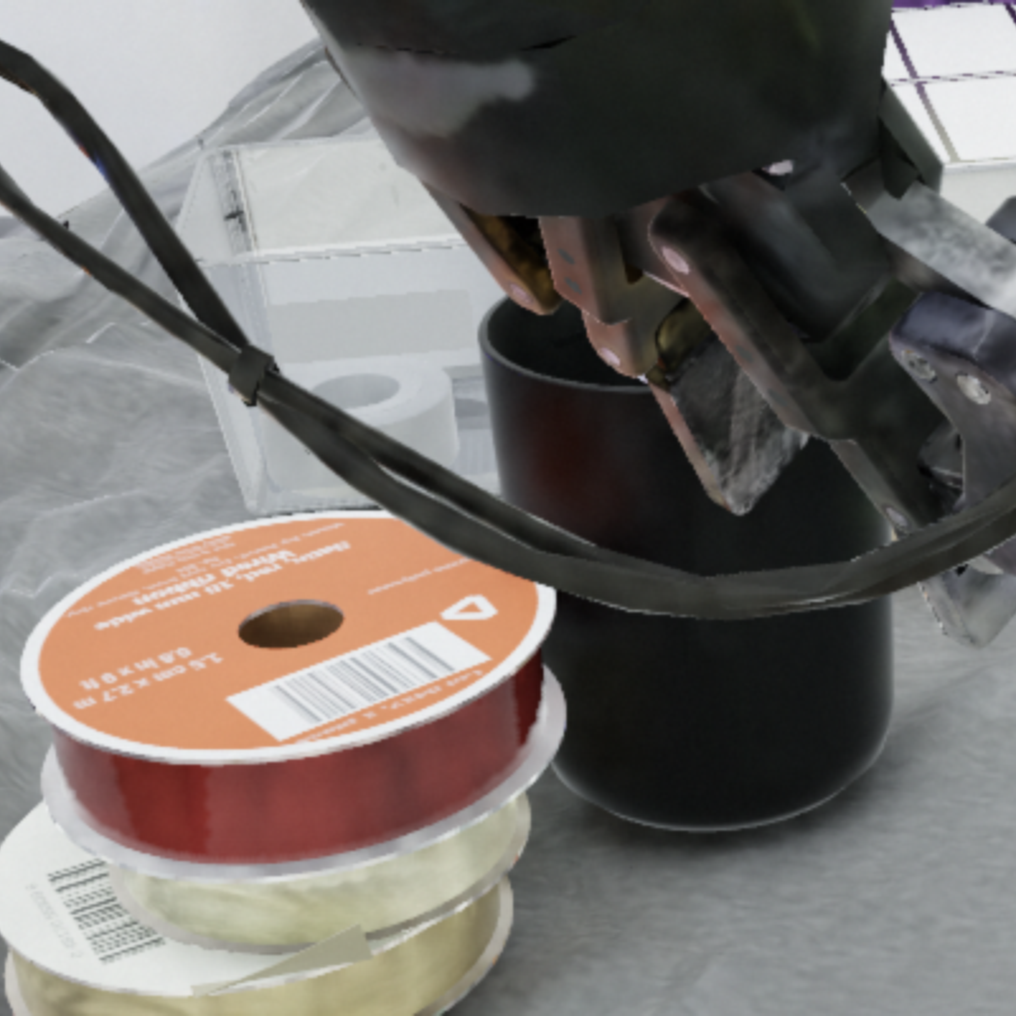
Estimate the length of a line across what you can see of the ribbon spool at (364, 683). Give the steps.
Real span ≈ 9.0 cm
Opposite edges: (53, 742), (540, 651)
Apparent span = √((540 − 53)² + (742 − 651)²) = 495 px
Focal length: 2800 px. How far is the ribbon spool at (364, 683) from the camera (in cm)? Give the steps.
Depth = focal length × real span ÷ apparent span = 2800 × 9.0 ÷ 495 = 50.9 cm
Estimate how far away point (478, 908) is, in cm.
53.8
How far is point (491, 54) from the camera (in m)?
0.324
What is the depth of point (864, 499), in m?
0.559
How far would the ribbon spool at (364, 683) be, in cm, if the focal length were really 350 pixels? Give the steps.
Depth = focal length × real span ÷ apparent span = 350 × 9.0 ÷ 495 = 6.4 cm
